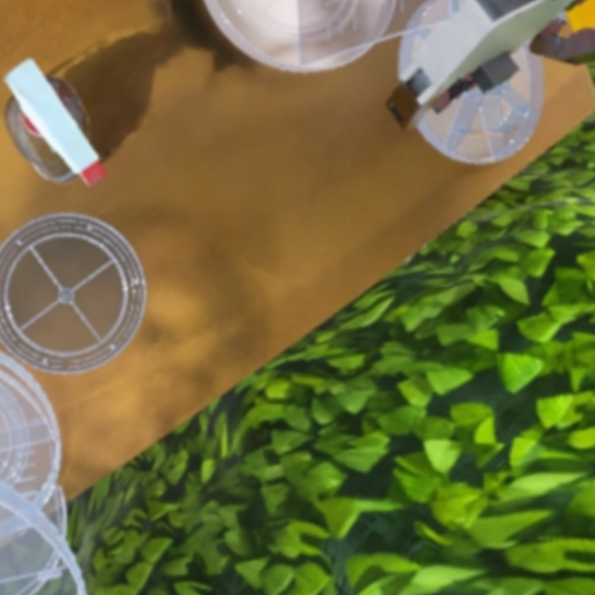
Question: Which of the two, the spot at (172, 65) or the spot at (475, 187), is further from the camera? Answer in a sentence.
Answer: The spot at (475, 187) sits farther back.

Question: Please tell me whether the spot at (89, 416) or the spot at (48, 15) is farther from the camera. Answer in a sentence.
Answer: It would be the spot at (89, 416).

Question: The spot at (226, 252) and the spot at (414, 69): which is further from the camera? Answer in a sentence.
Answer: The spot at (226, 252) is farther.

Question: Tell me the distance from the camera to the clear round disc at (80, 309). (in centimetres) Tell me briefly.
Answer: Looks like 61.8 cm.

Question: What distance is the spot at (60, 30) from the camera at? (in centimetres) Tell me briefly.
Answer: Approximately 55.5 cm.

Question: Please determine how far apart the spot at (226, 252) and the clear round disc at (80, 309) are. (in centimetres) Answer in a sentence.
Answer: I'd say 16.8 cm.

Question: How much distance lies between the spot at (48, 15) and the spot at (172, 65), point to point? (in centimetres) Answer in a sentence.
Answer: I get 14.0 cm.

